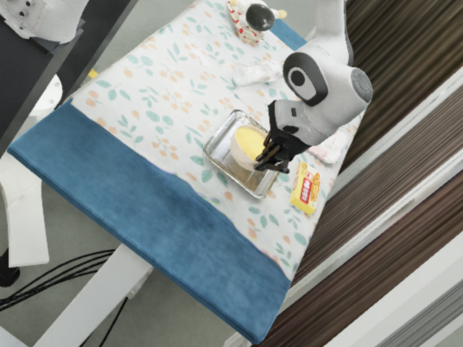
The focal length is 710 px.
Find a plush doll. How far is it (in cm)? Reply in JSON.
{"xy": [248, 5], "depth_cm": 203.9}
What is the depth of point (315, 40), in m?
1.441
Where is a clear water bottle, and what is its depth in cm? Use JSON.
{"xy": [266, 74], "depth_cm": 190.8}
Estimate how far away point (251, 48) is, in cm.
205.2
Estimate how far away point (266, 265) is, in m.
1.470
